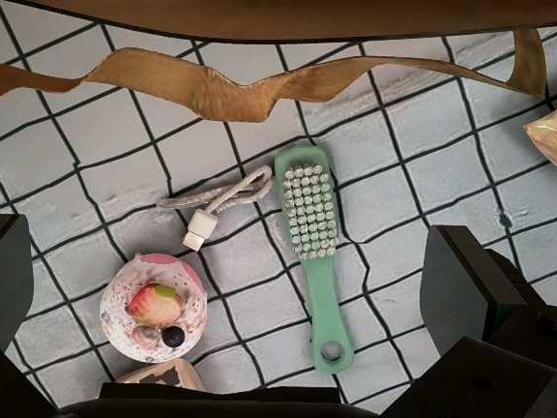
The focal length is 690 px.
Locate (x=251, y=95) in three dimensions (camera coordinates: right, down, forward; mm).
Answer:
(-9, -38, 233)

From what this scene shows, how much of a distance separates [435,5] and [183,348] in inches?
10.85

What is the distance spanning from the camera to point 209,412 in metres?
0.084

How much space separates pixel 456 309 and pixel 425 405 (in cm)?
5.4

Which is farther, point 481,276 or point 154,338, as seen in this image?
point 154,338

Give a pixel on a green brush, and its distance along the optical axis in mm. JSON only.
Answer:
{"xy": [299, 205], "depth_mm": 427}

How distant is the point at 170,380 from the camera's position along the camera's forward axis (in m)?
0.438

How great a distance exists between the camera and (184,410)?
3.29 inches

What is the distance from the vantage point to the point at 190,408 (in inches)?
3.31

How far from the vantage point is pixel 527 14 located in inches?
6.39

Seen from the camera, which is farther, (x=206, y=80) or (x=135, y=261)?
(x=135, y=261)

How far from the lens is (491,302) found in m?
0.114

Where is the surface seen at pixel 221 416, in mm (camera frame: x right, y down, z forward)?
(-7, 25, 83)

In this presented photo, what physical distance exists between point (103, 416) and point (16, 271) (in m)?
0.065

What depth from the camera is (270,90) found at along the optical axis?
221 millimetres

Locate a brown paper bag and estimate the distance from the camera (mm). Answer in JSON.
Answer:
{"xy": [225, 17], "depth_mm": 183}

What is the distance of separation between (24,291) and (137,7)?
0.237ft

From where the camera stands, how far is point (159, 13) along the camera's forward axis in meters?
0.162

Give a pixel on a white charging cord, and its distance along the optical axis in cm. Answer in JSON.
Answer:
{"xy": [192, 236], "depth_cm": 43.7}

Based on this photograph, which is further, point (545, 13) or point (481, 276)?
point (545, 13)
